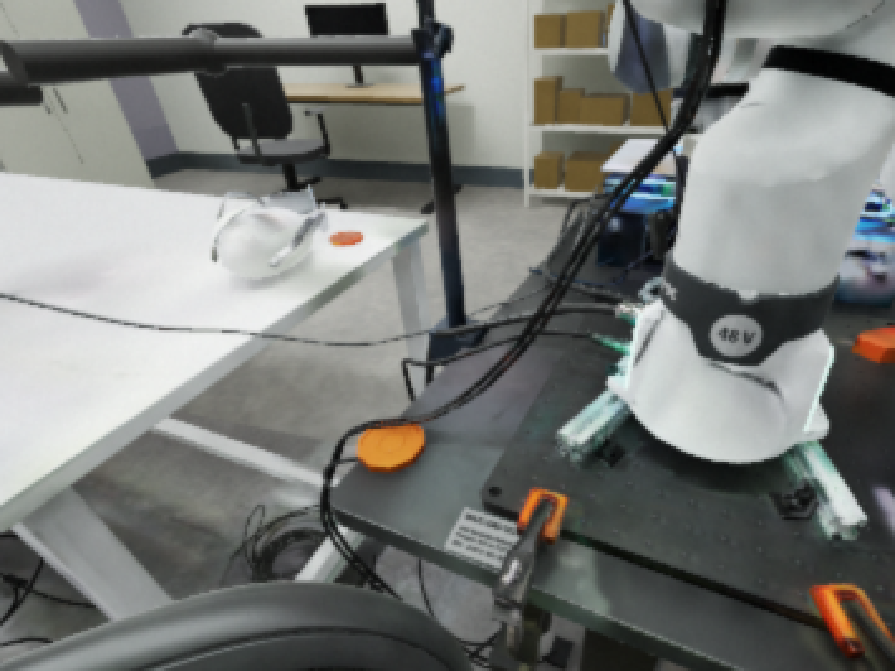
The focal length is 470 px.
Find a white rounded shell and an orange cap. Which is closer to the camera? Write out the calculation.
White rounded shell: at (260, 256), depth ≈ 73.1 cm
Orange cap: at (371, 445), depth ≈ 45.1 cm
Compare the depths: 45.1 < 73.1
Closer: orange cap
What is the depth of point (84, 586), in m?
0.53
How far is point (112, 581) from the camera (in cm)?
54.7
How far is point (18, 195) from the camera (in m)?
1.22
